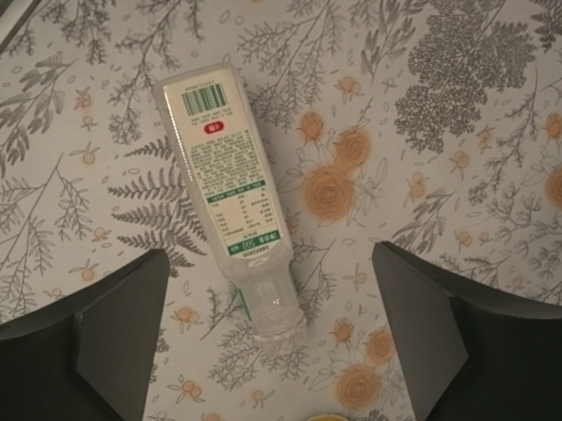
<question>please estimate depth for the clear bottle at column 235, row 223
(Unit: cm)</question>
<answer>Its depth is about 24.6 cm.</answer>
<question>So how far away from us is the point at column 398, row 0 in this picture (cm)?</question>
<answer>Roughly 31.0 cm.</answer>
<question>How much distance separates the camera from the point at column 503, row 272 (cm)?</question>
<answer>It's 33.4 cm away.</answer>
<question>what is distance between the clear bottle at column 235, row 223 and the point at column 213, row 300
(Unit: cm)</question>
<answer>Best guess: 8.8 cm.</answer>
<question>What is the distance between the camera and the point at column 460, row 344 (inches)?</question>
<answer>Somewhere near 3.3 in.</answer>
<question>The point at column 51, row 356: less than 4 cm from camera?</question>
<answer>no</answer>
